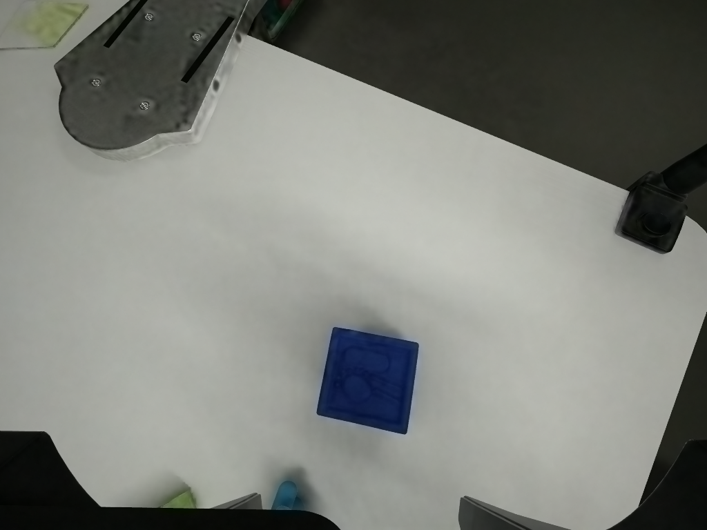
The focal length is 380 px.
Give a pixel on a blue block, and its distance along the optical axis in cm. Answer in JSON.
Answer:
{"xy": [380, 397], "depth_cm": 22.3}

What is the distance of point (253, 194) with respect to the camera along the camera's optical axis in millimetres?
383

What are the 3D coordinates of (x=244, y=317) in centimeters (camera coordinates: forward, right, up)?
(35.0, -10.1, -4.9)

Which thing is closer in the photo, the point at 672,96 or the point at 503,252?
the point at 503,252

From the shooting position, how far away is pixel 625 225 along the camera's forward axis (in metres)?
0.336

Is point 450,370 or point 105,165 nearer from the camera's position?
point 450,370

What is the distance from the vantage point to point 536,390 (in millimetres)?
315

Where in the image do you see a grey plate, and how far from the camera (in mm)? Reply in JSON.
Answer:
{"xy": [152, 56], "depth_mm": 412}

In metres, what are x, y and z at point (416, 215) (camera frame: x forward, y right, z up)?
(0.363, 0.061, 0.048)

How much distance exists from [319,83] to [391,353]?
12.55 inches

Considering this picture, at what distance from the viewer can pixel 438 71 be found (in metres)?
1.278

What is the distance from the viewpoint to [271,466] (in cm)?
31.5

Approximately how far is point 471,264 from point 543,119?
1092 millimetres

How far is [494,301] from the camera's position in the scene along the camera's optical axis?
1.103ft

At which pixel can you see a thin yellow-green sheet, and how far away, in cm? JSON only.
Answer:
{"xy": [37, 30], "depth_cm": 46.1}

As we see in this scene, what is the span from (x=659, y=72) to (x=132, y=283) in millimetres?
1603

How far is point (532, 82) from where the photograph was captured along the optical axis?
4.064 feet

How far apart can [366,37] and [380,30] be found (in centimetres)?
5.6

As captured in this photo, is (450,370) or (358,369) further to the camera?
(450,370)

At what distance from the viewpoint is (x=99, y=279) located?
0.371 metres
